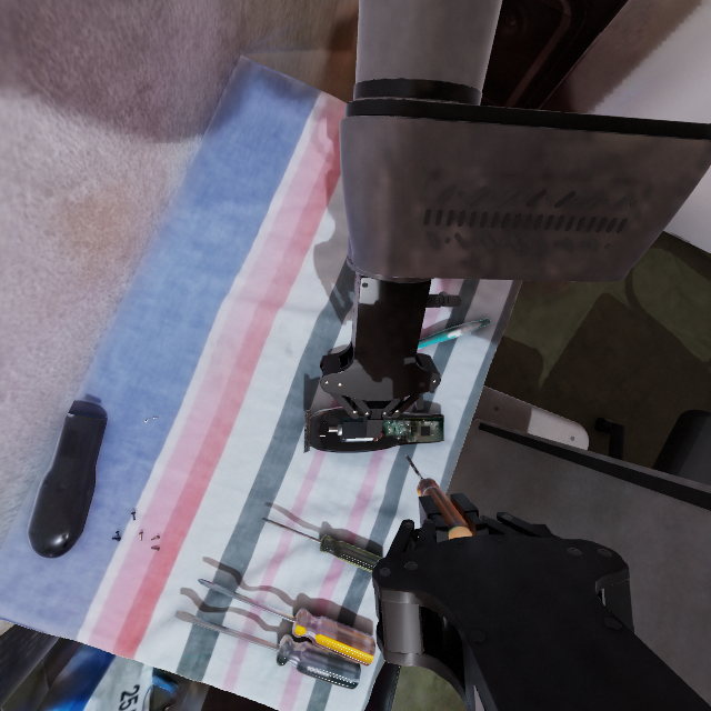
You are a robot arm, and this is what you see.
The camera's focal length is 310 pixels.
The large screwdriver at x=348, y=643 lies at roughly 29.4 centimeters from the camera.
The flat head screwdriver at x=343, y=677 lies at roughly 29.1 centimeters from the camera.
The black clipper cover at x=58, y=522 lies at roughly 28.1 centimeters from the camera.
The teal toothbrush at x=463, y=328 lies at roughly 33.2 centimeters from the camera.
